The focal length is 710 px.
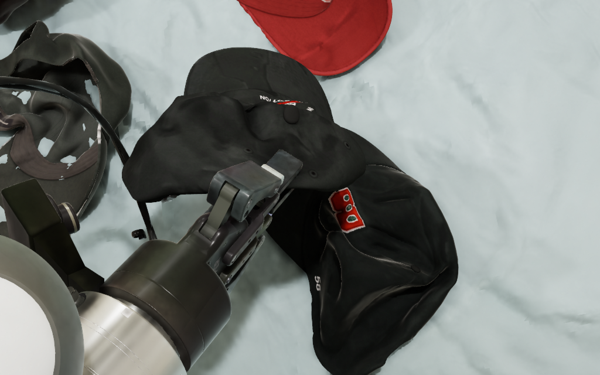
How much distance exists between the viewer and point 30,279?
273 mm

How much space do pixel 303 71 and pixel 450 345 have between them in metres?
0.325

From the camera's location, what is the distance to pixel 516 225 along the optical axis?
0.776 m

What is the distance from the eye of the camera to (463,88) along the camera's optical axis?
2.703ft

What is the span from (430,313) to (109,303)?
0.408 m

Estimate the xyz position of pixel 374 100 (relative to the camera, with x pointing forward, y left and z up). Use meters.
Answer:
(0.840, -0.087, 0.102)

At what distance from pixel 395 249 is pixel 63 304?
1.652ft

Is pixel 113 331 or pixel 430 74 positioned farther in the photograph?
pixel 430 74

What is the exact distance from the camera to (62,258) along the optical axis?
0.410 meters

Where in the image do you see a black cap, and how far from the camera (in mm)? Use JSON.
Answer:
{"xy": [249, 101], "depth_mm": 644}

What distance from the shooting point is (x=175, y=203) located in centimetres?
79.6

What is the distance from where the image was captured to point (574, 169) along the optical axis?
2.611 feet

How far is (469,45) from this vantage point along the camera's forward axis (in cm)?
83.6

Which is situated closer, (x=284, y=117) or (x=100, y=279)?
(x=100, y=279)

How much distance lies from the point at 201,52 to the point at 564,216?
447mm

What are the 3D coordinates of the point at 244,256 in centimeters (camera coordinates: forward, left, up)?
(49.2, 3.8, -4.8)

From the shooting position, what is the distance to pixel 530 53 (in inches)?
32.69

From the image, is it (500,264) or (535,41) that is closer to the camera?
(500,264)
